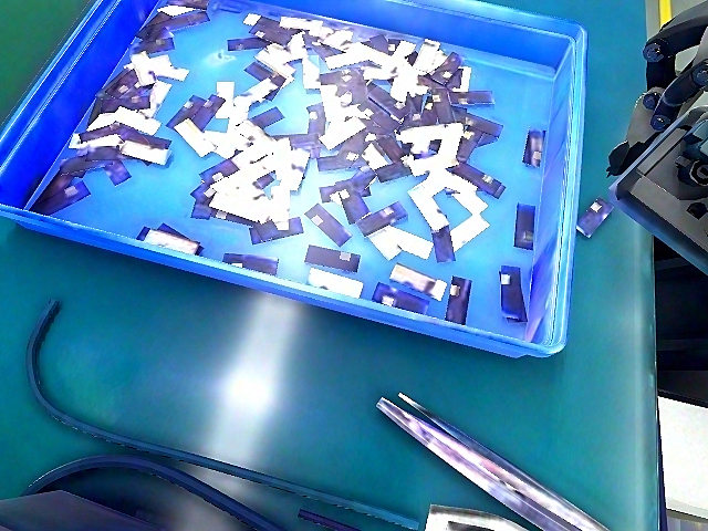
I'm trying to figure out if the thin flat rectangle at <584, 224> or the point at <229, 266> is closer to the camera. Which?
Between the thin flat rectangle at <584, 224> and the point at <229, 266>, the lens is nearest to the point at <229, 266>.

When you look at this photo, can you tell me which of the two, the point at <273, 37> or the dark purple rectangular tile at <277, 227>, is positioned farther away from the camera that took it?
Of the point at <273, 37> and the dark purple rectangular tile at <277, 227>, the one farther from the camera is the point at <273, 37>.

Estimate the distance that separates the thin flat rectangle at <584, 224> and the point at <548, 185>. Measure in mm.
Measured in 3D, the distance from the thin flat rectangle at <584, 224> to the point at <548, 185> is 38 mm.

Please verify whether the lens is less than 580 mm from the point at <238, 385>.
yes

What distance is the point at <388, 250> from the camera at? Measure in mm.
Relative to the camera, the point at <388, 250> sits at a depth of 272 mm.

